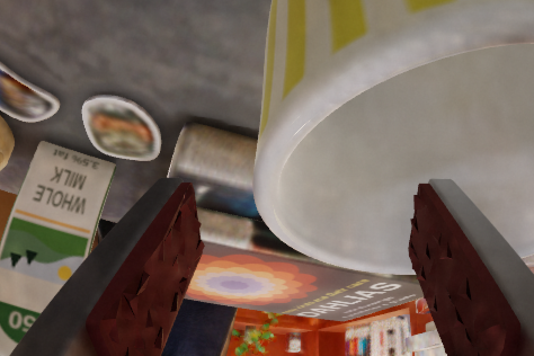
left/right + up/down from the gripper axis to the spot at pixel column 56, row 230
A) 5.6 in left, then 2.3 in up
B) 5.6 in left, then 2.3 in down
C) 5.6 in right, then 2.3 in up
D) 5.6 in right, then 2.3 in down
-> B
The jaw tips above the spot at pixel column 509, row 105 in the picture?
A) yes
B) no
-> B
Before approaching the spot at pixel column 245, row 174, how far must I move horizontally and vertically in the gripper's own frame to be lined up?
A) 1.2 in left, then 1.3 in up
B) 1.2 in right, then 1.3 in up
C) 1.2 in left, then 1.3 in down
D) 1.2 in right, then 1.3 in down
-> C
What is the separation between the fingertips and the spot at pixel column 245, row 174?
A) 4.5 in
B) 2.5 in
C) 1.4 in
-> A
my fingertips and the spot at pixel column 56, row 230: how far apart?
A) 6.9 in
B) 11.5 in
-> A
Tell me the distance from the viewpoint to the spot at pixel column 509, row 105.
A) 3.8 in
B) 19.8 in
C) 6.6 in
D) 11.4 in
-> A
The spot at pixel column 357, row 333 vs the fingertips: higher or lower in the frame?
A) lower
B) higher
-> A
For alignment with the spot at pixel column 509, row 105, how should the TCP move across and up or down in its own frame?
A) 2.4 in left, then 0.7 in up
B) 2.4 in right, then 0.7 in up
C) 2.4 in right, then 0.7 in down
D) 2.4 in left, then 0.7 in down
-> B
